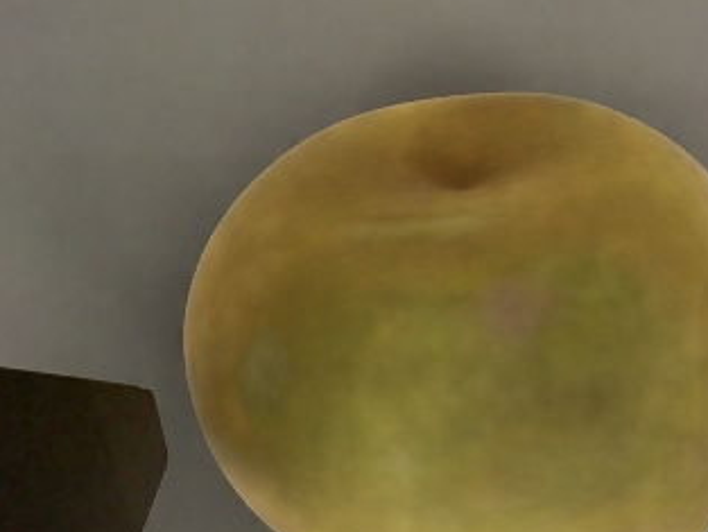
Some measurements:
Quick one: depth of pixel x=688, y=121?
~14.9 cm

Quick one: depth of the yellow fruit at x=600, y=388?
~8.7 cm

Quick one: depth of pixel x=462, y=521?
~9.1 cm

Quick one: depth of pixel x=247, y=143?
~15.8 cm

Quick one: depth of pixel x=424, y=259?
~9.3 cm

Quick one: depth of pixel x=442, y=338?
~8.9 cm

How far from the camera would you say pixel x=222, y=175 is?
~15.9 cm

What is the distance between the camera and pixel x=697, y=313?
~9.1 cm

